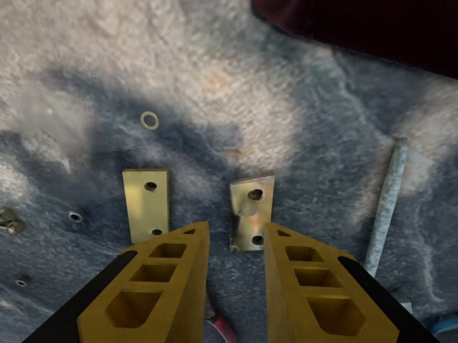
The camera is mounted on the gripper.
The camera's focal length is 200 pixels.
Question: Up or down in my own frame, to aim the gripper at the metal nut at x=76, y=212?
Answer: down

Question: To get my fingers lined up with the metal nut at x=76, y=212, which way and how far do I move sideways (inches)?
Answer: 4.4 left

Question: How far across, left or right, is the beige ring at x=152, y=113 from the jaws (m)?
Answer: 0.044 left

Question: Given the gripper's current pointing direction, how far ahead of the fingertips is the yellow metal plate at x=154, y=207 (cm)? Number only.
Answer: 2.9

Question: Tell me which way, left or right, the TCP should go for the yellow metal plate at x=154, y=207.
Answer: left

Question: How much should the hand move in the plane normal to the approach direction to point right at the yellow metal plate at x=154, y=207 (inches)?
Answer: 2.1 left / 0.6 down

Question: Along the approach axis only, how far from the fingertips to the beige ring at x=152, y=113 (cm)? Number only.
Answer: 3.2

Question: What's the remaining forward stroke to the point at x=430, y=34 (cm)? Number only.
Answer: 3.1

